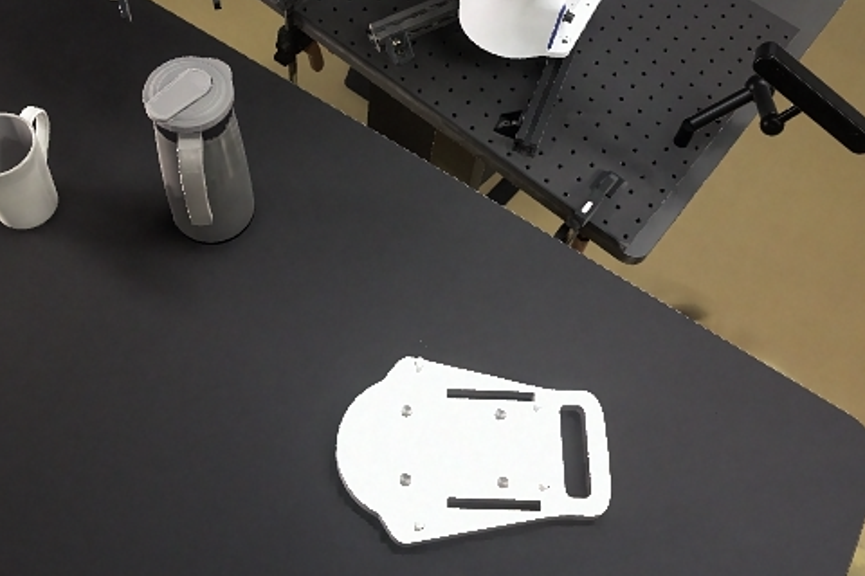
Check whether the grey flask lid at (170, 99) measures more than 0.2 m from side to side.
A) Yes B) No
B)
the metal plate at (420, 458), width
A) 0.082 m B) 0.166 m C) 0.338 m
B)
